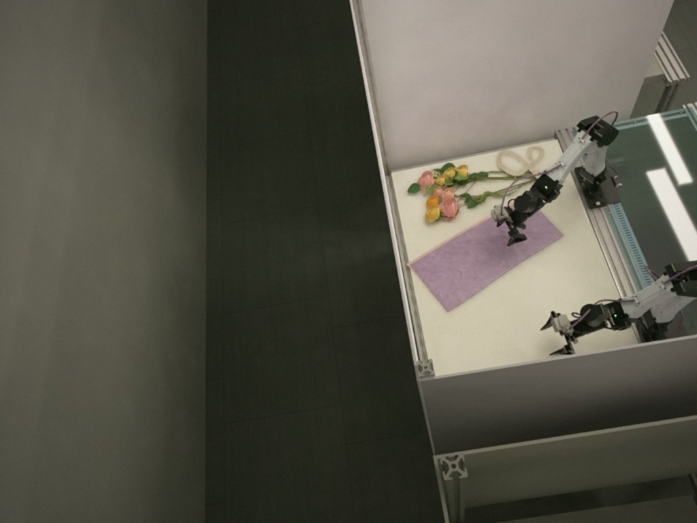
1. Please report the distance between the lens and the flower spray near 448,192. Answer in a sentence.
The distance from the camera to the flower spray near 448,192 is 7.5 ft.
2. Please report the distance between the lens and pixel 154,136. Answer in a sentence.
The distance from the camera to pixel 154,136 is 9.5 ft.
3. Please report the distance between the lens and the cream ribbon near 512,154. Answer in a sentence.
The distance from the camera to the cream ribbon near 512,154 is 7.8 ft.
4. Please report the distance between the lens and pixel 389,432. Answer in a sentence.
The distance from the camera to pixel 389,432 is 8.8 ft.
